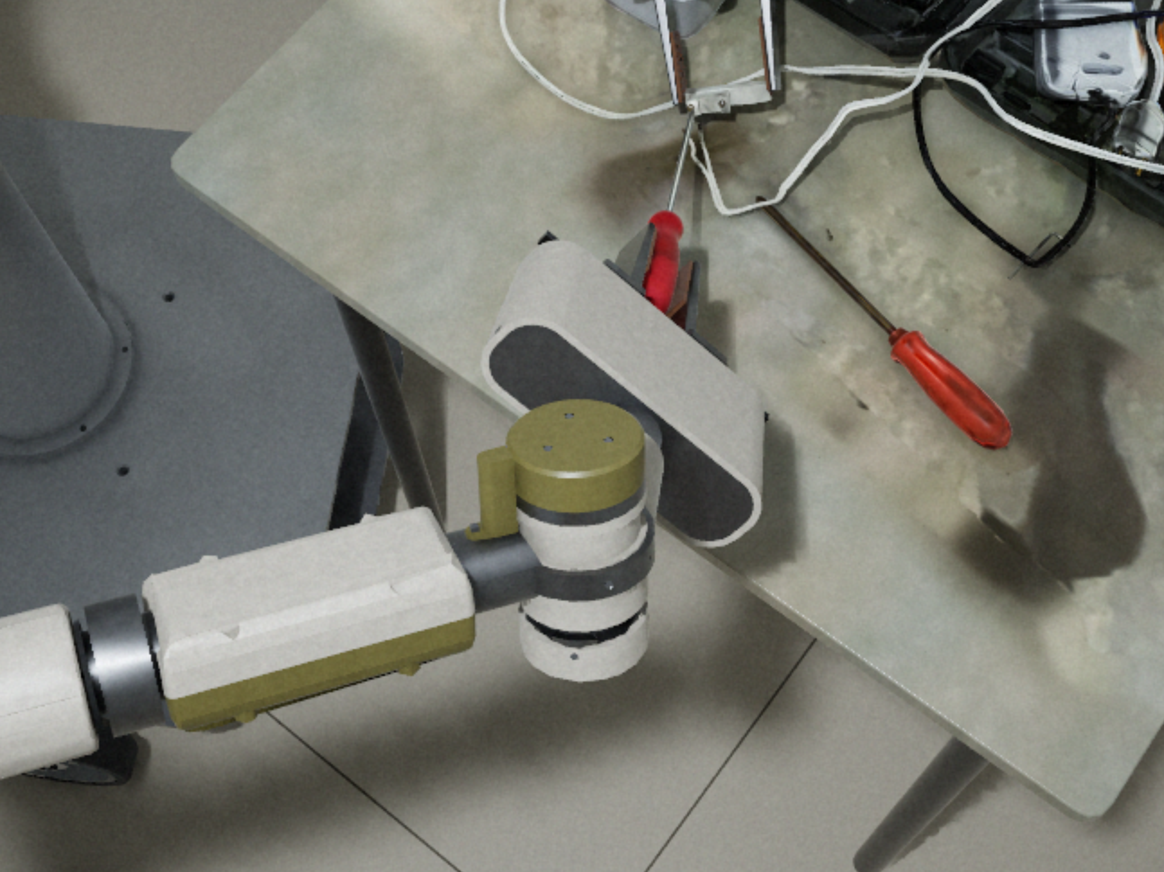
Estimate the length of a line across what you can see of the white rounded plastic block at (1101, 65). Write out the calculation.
True size ≈ 7.4 cm
Endpoints: (1034, 72), (1147, 61)
Size in the image = √((1147 − 1034)² + (72 − 61)²) = 114 px
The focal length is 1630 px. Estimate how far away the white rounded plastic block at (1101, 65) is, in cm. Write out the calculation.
Depth = focal length × true size ÷ size in the image = 1630 × 7.4 ÷ 114 = 105.8 cm
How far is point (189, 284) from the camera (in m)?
1.633
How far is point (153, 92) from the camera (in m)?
2.192
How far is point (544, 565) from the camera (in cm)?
59.8
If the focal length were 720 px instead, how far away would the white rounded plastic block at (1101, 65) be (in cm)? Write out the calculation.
Depth = focal length × true size ÷ size in the image = 720 × 7.4 ÷ 114 = 46.7 cm
